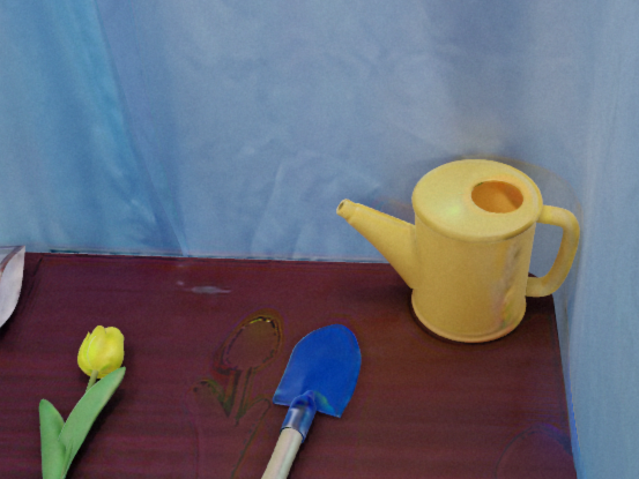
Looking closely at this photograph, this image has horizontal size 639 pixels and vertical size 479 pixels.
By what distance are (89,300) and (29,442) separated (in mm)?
151

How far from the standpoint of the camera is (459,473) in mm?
723

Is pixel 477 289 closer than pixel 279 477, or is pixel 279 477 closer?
pixel 279 477

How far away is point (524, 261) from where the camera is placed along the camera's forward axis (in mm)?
781

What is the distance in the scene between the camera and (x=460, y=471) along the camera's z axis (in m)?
0.724

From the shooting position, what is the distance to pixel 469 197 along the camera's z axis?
77.1cm

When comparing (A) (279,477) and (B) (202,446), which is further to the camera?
(B) (202,446)

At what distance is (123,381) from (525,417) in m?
0.317

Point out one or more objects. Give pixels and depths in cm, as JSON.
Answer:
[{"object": "blue trowel", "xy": [328, 384], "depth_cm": 78.7}, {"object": "yellow watering can", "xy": [457, 301], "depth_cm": 79.1}]

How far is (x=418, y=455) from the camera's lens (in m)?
0.736

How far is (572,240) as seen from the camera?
2.564 feet

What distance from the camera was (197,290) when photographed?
2.877 ft

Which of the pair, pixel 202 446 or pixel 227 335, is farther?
pixel 227 335

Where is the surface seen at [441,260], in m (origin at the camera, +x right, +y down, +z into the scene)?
(0.095, 0.016, 0.770)

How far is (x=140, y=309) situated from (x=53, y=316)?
73 mm

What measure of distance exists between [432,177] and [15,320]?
0.374 m

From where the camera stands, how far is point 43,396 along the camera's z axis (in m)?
0.793

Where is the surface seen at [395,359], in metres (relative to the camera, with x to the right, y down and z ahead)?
(0.062, 0.097, 0.808)
